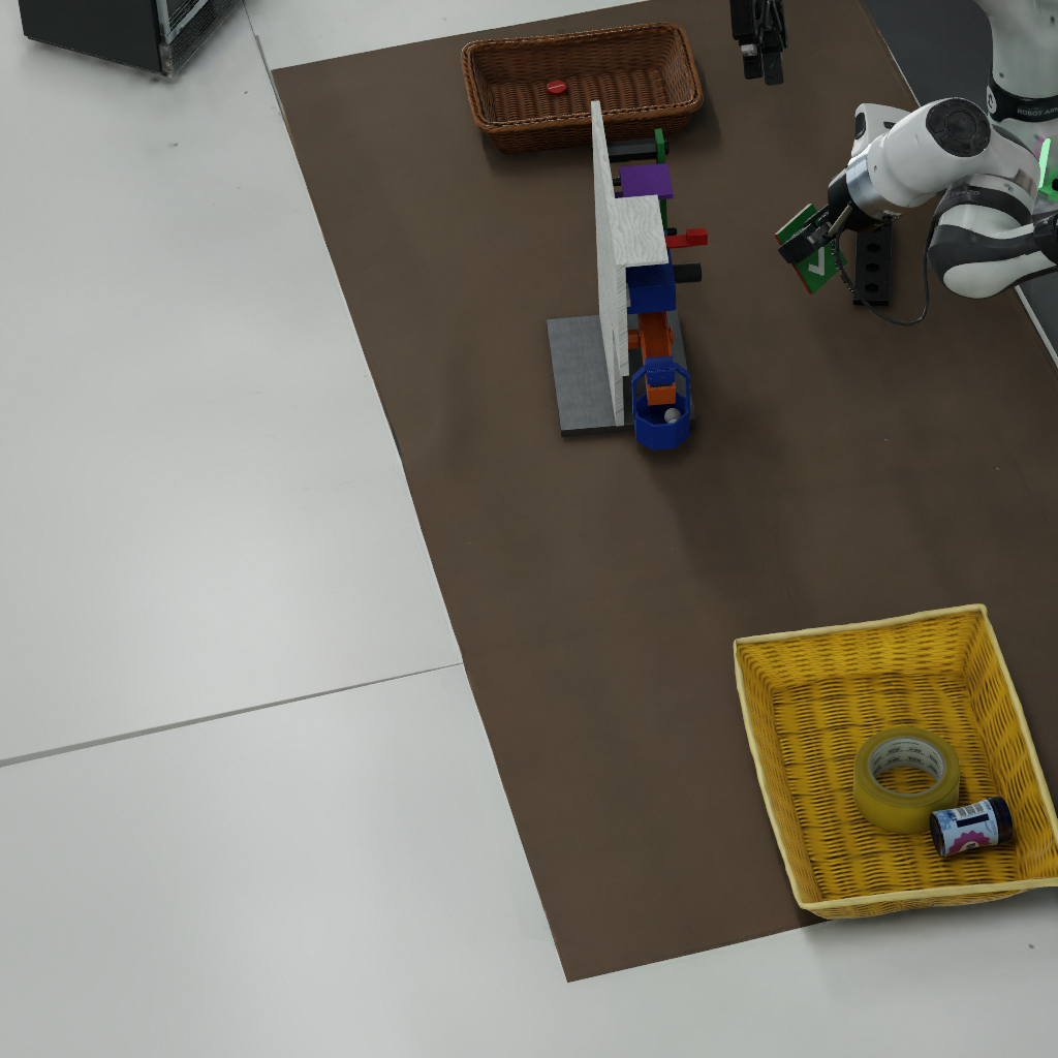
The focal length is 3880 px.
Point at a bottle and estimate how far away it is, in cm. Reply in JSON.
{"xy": [981, 817], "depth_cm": 407.3}
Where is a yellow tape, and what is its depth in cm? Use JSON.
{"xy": [910, 814], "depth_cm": 409.5}
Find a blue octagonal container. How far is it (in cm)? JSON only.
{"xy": [650, 434], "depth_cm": 450.0}
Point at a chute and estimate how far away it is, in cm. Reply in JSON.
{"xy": [656, 337], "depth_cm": 452.5}
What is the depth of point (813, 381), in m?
4.651
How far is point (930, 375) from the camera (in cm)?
465.1
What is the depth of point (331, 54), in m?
5.159
